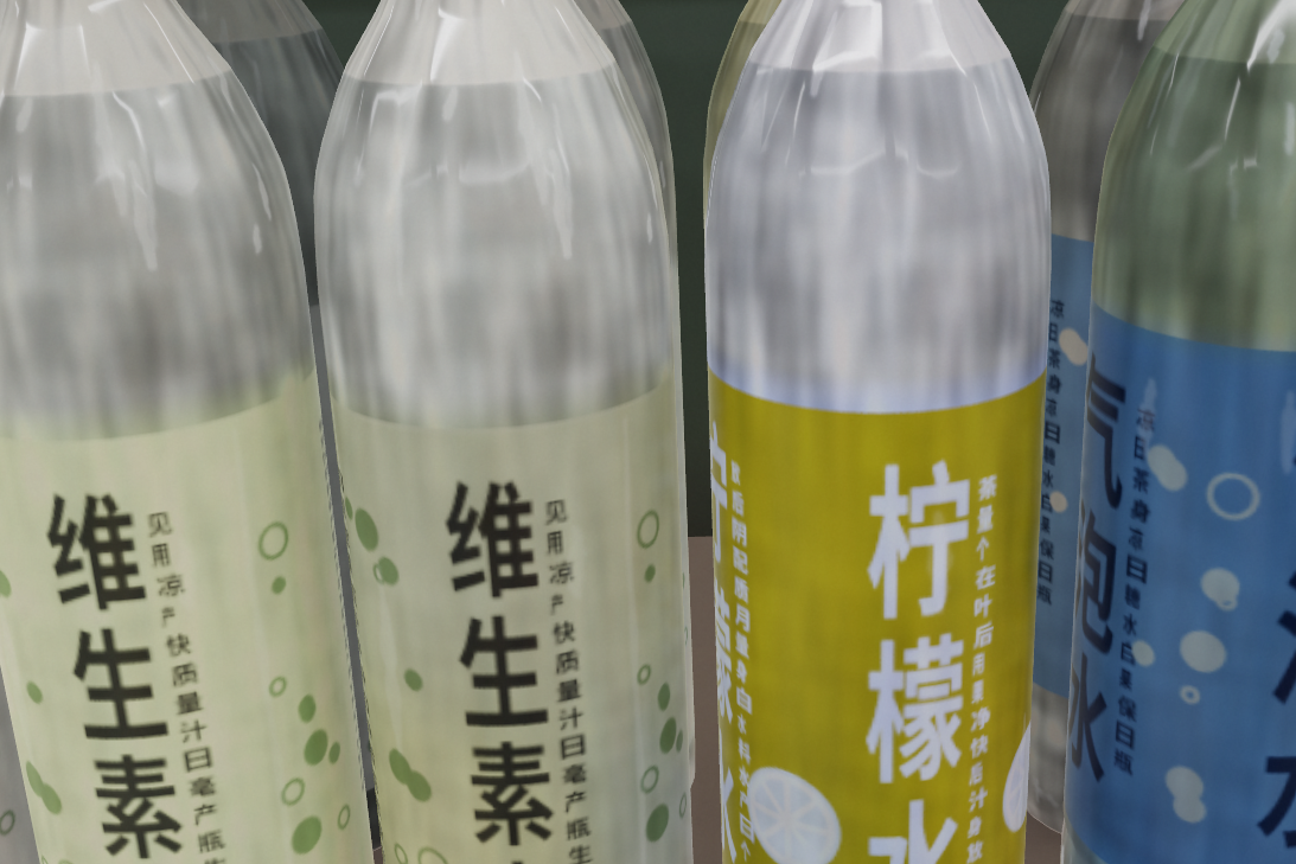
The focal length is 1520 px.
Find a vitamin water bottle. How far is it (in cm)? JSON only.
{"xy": [543, 528], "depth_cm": 25.5}
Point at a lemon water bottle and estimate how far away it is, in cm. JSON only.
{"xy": [876, 805], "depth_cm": 27.5}
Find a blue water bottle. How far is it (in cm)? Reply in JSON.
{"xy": [1265, 103], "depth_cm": 24.0}
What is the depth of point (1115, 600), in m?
0.28
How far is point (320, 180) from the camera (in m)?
0.25
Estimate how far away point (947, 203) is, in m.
0.24
